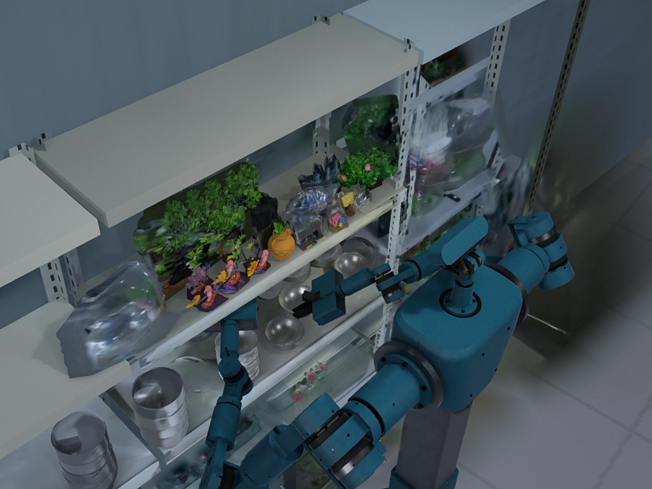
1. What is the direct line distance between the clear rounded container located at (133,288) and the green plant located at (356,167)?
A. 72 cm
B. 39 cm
A
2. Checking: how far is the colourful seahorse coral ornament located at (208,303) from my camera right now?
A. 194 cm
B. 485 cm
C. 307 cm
A
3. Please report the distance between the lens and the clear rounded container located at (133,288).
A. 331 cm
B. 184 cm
B
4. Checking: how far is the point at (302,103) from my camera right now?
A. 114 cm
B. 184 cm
B
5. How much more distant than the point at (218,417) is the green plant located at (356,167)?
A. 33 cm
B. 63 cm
A
